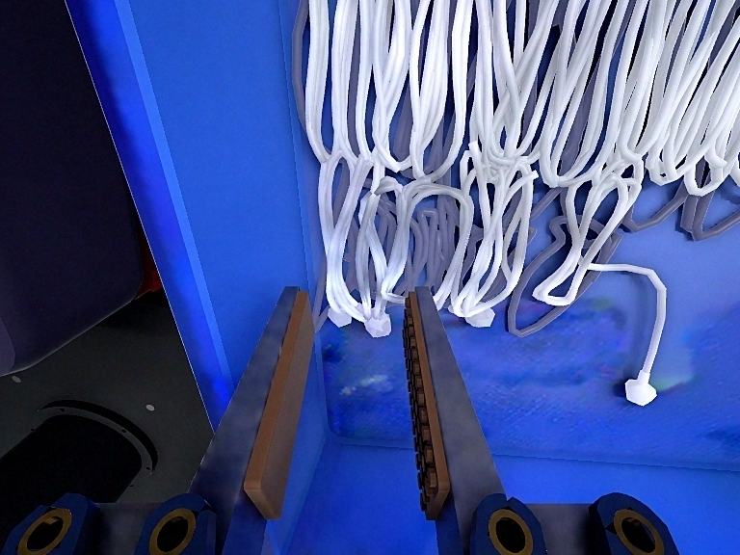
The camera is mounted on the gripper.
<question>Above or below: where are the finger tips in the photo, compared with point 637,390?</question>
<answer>above</answer>
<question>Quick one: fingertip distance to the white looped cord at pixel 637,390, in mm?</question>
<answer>about 208 millimeters</answer>
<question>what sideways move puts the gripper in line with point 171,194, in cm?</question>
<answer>left: 5.4 centimeters</answer>
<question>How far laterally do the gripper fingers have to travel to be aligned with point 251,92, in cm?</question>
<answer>left: 4.2 centimeters</answer>
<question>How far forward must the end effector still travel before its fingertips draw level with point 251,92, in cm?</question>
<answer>about 6.5 centimeters</answer>
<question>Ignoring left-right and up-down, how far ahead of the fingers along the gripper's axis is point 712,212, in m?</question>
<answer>about 0.072 meters</answer>
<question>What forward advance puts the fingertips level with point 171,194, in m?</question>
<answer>about 0.014 meters</answer>
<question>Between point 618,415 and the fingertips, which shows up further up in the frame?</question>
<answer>the fingertips</answer>
